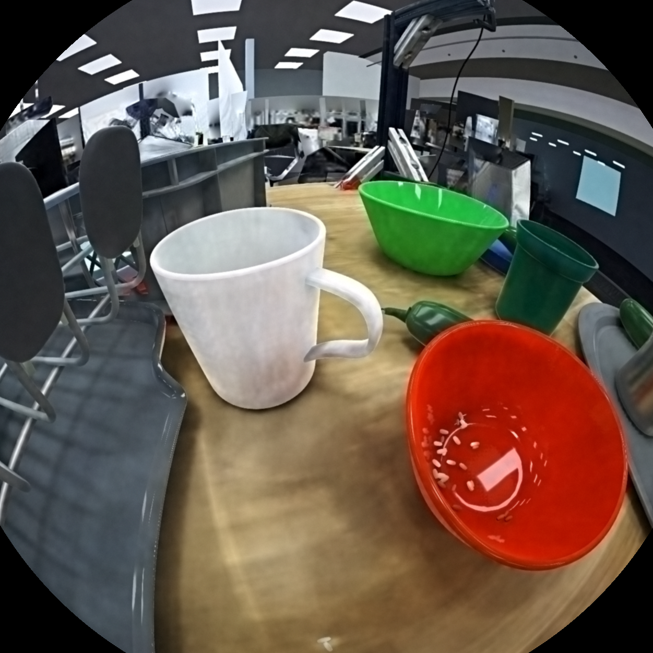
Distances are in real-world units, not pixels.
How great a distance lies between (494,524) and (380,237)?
0.774 ft

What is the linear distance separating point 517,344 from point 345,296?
0.095 meters

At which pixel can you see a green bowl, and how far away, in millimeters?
(429, 241), 195 millimeters

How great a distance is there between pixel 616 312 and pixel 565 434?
29.5 centimetres

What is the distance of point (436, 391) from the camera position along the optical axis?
0.358 feet

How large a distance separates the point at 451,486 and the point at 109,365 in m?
0.193

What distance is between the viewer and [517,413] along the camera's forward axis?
0.368 ft

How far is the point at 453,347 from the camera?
0.351ft

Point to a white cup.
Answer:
(248, 351)

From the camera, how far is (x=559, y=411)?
0.093 m

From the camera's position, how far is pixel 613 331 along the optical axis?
0.595ft

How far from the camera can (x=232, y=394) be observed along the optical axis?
0.118 m

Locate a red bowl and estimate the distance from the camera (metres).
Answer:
(495, 462), 0.100 metres

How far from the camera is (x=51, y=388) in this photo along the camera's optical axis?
7.3 centimetres

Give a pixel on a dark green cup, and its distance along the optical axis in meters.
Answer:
[528,285], 0.150 meters

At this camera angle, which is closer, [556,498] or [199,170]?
[556,498]

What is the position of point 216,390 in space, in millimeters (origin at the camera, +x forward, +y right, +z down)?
(124, -56, 32)

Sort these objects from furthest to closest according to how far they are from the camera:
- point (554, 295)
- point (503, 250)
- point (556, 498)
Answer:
point (503, 250), point (554, 295), point (556, 498)

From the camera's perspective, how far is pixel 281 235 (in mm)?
129

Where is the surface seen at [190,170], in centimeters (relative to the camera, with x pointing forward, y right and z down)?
(14.0, -9.2, -10.5)

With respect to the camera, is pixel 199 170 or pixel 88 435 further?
pixel 199 170
